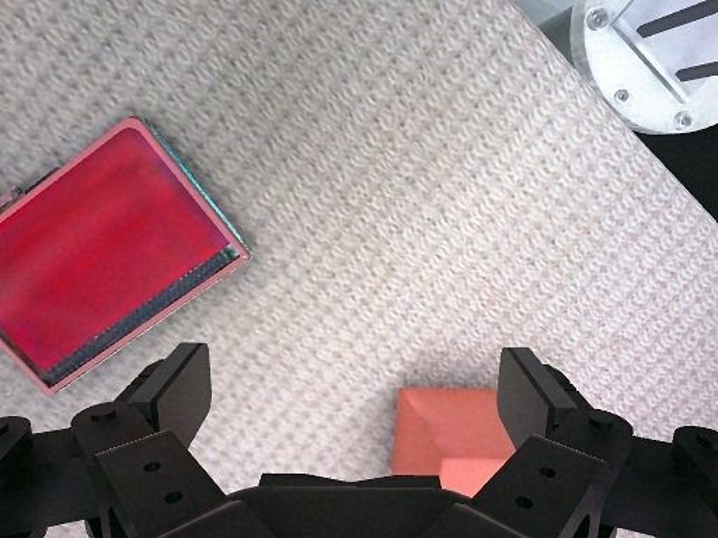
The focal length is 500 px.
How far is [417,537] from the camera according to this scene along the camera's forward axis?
7.3cm

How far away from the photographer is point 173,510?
2.71 inches

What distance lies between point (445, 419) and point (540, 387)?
5.49 inches

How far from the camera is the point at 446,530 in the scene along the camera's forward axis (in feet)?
0.205

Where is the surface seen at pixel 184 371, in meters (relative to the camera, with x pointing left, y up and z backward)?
(0.044, -0.026, -0.126)

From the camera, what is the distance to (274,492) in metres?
0.081

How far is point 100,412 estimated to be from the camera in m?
0.100

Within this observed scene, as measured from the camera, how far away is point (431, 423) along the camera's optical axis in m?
0.244

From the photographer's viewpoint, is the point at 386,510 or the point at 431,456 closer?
the point at 386,510

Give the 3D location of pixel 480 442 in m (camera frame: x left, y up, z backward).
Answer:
(-0.056, -0.080, -0.232)

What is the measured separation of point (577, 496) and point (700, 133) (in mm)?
745

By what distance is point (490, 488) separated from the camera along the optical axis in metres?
0.074

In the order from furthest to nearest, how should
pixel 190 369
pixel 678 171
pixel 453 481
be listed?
pixel 678 171
pixel 453 481
pixel 190 369

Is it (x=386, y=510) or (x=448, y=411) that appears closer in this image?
(x=386, y=510)

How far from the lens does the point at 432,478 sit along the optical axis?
0.087m

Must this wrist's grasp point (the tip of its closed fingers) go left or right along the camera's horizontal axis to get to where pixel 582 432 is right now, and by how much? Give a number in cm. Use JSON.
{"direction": "right", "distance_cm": 4.5}

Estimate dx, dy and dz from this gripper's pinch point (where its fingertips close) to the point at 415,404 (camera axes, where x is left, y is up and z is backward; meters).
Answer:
(-0.031, -0.041, -0.110)

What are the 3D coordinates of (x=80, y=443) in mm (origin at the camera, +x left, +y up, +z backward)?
(51, -32, -92)

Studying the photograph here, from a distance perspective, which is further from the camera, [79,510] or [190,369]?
[190,369]

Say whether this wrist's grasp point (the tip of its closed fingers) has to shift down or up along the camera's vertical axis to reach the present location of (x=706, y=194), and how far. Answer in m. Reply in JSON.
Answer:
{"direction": "up", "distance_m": 0.115}

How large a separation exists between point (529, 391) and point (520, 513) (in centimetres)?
5.5

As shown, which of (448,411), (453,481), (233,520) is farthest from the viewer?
(448,411)

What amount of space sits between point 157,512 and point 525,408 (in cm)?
8.8

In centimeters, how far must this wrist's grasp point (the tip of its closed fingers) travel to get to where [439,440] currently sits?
9.9

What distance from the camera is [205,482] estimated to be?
2.93 inches

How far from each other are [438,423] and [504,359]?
114 mm
